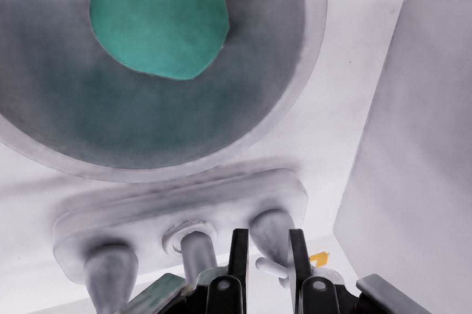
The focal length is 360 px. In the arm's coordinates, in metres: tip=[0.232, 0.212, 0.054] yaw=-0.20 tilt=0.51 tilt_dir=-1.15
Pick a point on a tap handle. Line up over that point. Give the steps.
Tap handle: pixel (105, 291)
Where the gripper would land: (233, 157)
Gap right in the image ≈ -0.083 m
Gap up in the image ≈ -0.033 m
Image right, in the arm's axes = (cos(yaw), sin(yaw)) = (cos(-0.20), sin(-0.20)) = (0.980, -0.199)
Image up, in the arm's axes = (-sin(yaw), cos(yaw)) = (0.199, 0.980)
Move = gap right · image right + gap up · image up = -0.083 · (0.980, -0.199) + (-0.033) · (0.199, 0.980) = (-0.088, -0.016) m
Goal = tip + move = (0.232, 0.212) + (-0.088, -0.016) = (0.144, 0.196) m
Distance to move = √((-0.088)² + (-0.016)²) = 0.089 m
Already lined up (within 0.02 m)? 0.089 ≥ 0.02, so no
